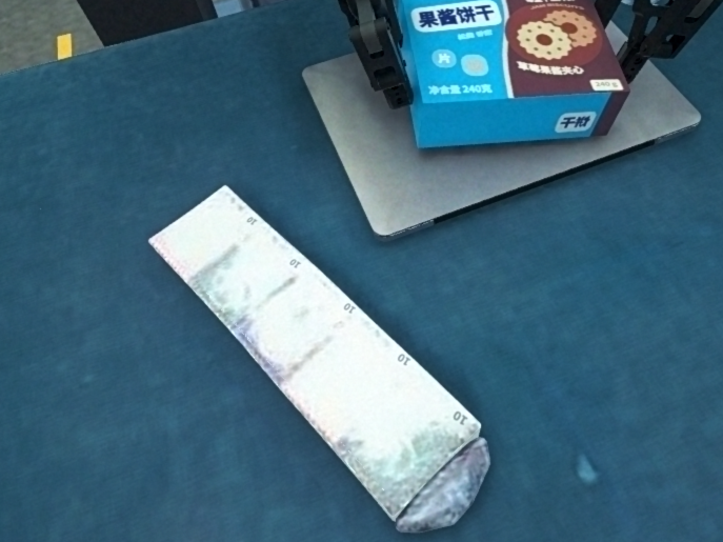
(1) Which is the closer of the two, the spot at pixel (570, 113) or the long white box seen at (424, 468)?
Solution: Pretty sure it's the long white box seen at (424, 468).
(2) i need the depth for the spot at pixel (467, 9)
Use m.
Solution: The camera is 0.455 metres from the spot at pixel (467, 9).
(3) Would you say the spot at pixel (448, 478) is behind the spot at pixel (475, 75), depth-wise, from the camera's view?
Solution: No
